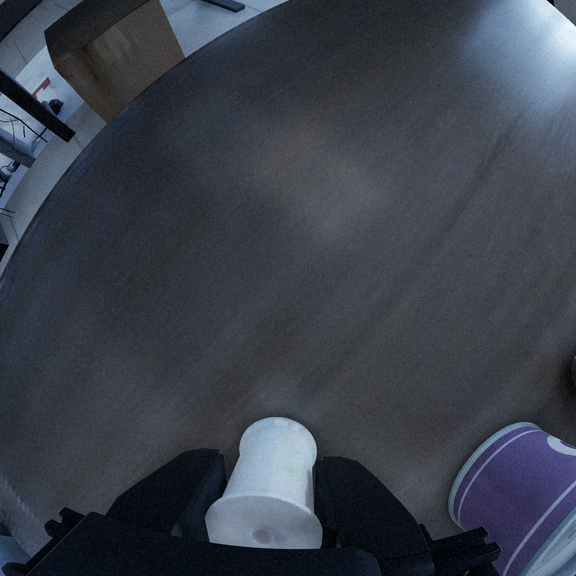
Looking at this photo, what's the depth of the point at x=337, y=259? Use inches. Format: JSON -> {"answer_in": 4.1}
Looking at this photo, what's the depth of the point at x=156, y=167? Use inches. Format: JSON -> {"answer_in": 4.3}
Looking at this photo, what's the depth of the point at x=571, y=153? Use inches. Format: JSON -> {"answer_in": 4.0}
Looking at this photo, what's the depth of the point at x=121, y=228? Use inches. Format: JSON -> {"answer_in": 4.2}
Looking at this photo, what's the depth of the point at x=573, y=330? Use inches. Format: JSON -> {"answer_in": 3.8}
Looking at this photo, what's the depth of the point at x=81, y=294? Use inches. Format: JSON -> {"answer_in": 4.2}
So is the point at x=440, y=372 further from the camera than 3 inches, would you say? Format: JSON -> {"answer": true}
